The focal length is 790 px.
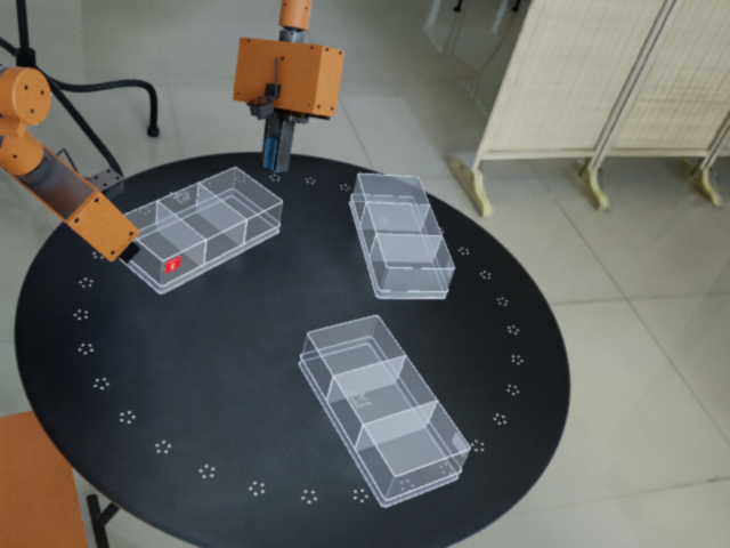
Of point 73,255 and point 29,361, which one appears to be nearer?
point 29,361

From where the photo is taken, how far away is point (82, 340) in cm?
89.8

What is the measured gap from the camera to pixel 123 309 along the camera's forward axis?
945 mm

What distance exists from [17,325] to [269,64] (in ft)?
1.533

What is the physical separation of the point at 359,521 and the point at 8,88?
1.691 feet

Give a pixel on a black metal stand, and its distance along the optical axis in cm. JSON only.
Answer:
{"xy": [24, 53], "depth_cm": 208.7}

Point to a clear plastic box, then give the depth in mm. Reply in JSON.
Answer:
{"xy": [243, 210], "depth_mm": 1045}

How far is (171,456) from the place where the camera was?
81.2cm

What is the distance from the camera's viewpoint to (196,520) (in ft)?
2.513

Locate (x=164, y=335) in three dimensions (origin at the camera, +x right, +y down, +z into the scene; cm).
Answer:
(-23.6, 7.2, 93.0)

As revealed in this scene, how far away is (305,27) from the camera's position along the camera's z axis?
3.478 feet

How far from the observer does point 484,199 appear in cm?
251.1

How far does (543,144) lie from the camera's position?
8.388ft

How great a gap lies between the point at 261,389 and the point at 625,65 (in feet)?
6.432

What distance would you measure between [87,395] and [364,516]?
321mm

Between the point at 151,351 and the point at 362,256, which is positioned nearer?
the point at 151,351

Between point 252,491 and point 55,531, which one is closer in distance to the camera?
point 252,491

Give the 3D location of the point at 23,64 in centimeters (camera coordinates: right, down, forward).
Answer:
(-90.6, -55.5, 209.4)

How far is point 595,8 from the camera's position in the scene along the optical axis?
2239 mm
